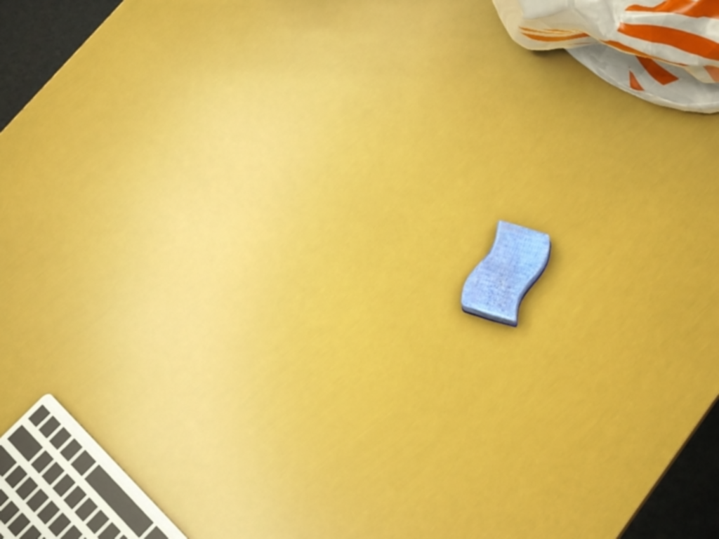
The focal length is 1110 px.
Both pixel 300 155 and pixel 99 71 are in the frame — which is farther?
pixel 99 71

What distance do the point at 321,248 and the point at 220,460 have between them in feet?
0.885

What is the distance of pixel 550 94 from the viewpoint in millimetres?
1315

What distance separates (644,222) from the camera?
48.30 inches

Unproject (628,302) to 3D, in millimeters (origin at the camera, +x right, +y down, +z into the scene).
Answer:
(290, 35, 1194)

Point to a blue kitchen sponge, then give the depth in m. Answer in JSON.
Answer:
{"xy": [500, 274], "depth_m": 1.212}

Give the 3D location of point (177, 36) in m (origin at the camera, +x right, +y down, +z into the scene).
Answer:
(-0.239, -0.308, 1.459)

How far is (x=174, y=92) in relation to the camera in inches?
56.03

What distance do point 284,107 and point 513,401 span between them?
1.561 ft

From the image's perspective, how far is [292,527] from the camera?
1.167 m

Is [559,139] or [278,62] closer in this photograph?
[559,139]

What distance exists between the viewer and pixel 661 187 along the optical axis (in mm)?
1239

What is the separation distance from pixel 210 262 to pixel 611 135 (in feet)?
1.611

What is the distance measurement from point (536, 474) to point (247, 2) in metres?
0.726

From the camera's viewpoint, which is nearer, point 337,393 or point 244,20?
point 337,393

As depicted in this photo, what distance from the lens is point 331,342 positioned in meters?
1.242

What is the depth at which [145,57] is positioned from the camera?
57.28 inches

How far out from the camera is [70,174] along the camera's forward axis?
55.26 inches
